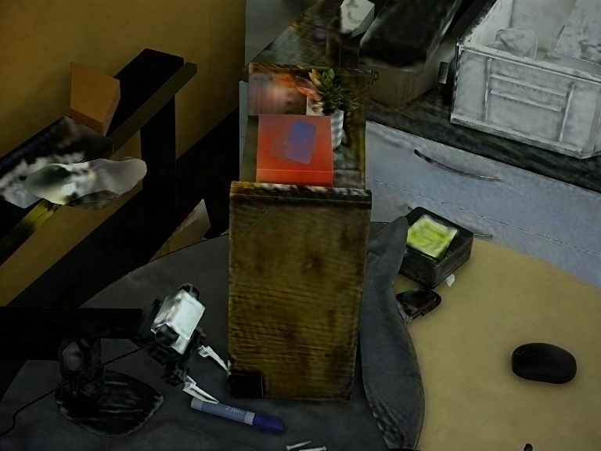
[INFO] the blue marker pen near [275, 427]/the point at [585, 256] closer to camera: The blue marker pen near [275, 427]
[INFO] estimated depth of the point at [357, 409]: 1.61m
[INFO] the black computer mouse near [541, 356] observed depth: 1.67m
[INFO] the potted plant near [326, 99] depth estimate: 1.60m
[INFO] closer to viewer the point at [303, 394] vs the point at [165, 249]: The point at [303, 394]
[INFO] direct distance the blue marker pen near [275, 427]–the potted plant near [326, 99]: 0.45m
